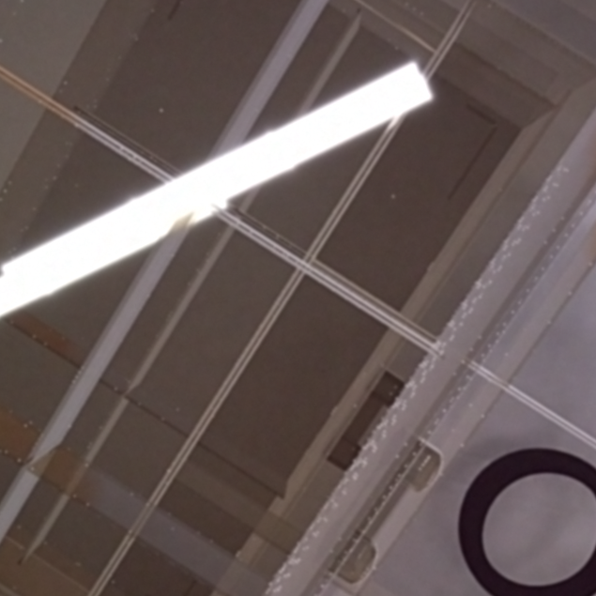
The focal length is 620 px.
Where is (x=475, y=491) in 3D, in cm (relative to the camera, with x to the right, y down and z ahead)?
(5.0, 5.5, 17.6)

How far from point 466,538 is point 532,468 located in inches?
1.06

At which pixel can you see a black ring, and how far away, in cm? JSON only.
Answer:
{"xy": [475, 498], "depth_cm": 17.5}

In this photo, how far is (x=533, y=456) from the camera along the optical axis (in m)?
0.173

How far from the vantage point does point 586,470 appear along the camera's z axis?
0.563 ft

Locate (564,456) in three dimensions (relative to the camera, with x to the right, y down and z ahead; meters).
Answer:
(0.074, 0.044, 0.174)

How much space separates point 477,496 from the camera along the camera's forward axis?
174 mm

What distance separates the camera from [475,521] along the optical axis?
6.86 inches

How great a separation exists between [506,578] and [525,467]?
0.118 feet

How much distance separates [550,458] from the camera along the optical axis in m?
0.173

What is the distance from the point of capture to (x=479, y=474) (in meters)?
0.180

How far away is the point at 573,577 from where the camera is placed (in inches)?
7.10

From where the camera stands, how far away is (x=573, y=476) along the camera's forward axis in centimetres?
17.2
